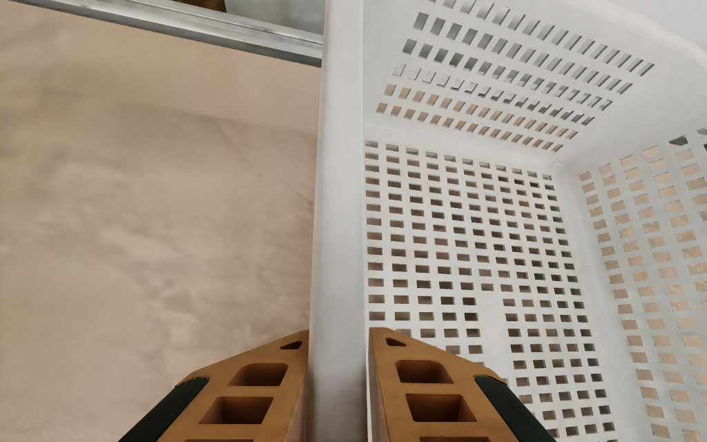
the spot at <569, 55> distance from viewpoint ... 19.1 cm
the spot at <9, 38> distance from viewpoint ... 22.3 cm
the white plastic basket near <676, 65> distance from viewpoint ... 20.1 cm
the spot at <406, 65> distance from viewpoint ... 18.8 cm
the spot at <320, 16> distance from viewpoint ... 34.2 cm
the spot at <299, 371> distance from viewpoint ... 6.9 cm
